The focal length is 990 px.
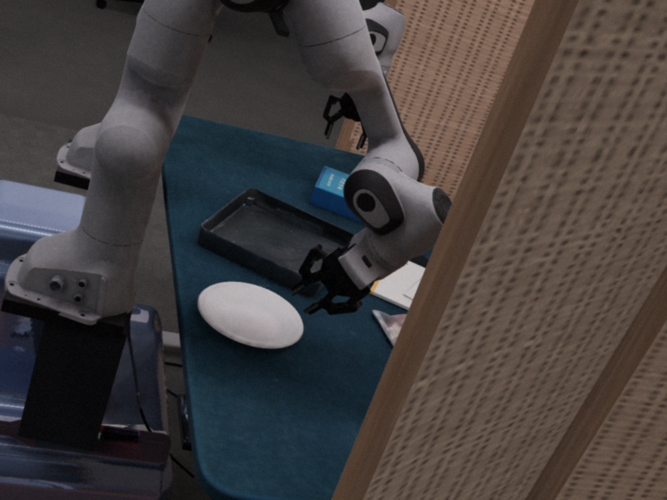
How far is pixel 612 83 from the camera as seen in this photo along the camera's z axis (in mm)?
879

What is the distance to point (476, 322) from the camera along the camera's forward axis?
97.1 cm

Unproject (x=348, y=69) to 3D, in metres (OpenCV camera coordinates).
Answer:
(0.022, -0.268, 1.468)

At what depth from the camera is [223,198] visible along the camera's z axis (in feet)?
7.476

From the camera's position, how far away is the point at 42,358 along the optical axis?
1726 millimetres

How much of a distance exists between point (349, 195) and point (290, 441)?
41.3 centimetres

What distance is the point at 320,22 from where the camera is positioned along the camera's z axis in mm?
1436

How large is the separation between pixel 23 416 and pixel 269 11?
34.56 inches

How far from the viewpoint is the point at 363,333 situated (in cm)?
197.3

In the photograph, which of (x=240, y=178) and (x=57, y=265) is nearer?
(x=57, y=265)

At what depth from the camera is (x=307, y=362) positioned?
1.822 m

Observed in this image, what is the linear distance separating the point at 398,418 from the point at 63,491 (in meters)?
1.153

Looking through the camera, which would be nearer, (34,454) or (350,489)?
(350,489)

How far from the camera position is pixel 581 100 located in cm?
85.9

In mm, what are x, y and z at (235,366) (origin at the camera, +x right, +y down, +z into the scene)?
(-172, 205, 1736)

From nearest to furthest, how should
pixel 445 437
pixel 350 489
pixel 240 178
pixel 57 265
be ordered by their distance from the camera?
1. pixel 350 489
2. pixel 445 437
3. pixel 57 265
4. pixel 240 178

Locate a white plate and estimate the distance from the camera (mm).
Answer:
(259, 307), 1924 mm

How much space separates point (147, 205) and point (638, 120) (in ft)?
2.970
